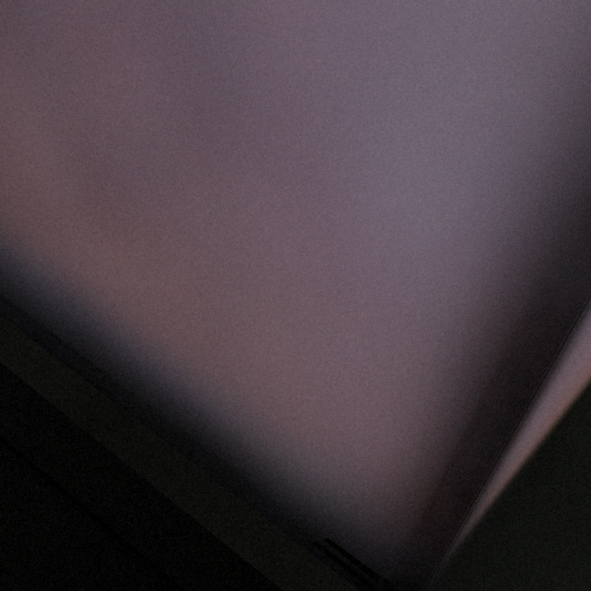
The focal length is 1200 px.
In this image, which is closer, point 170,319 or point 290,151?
point 290,151

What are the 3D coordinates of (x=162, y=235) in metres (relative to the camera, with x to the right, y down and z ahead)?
(-0.114, -0.051, 1.029)

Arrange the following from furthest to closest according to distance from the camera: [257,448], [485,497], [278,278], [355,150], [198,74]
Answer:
[257,448]
[485,497]
[278,278]
[198,74]
[355,150]

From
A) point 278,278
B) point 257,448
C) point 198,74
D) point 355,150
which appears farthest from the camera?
point 257,448

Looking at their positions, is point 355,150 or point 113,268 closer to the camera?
point 355,150

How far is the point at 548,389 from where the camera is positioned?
934 millimetres

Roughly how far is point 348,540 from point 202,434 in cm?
17.7

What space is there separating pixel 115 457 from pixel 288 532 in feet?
0.622

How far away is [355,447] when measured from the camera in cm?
102.9

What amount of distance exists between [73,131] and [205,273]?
6.55 inches

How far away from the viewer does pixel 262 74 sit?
0.848m

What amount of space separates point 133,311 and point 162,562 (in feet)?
0.765

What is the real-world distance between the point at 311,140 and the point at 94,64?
21.4 cm

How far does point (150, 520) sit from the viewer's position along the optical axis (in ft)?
3.558

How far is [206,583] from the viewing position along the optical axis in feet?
3.460

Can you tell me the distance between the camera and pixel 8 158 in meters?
1.109

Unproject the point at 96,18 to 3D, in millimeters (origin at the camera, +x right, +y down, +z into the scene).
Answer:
(-153, -214, 924)

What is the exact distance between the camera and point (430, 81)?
759mm

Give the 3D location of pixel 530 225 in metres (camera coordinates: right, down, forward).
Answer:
(0.152, -0.045, 0.774)

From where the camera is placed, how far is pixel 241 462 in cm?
115.8

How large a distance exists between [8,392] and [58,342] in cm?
11.3

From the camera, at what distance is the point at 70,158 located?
105.0 cm

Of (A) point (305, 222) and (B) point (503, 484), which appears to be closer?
(A) point (305, 222)
